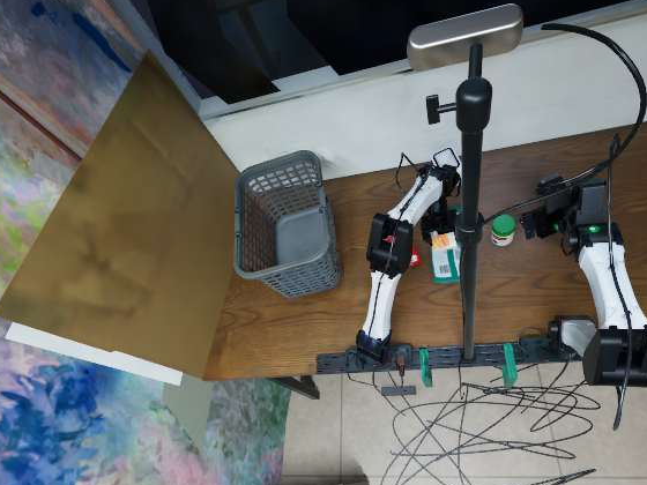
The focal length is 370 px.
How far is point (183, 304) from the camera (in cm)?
117.7
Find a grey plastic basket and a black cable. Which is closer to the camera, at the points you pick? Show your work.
Grey plastic basket: pixel (296, 265), depth ≈ 101.3 cm
Black cable: pixel (642, 97), depth ≈ 28.8 cm
Comparison: 28.8 < 101.3
Closer to the camera: black cable
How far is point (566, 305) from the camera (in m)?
1.05
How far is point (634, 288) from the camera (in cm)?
102.4
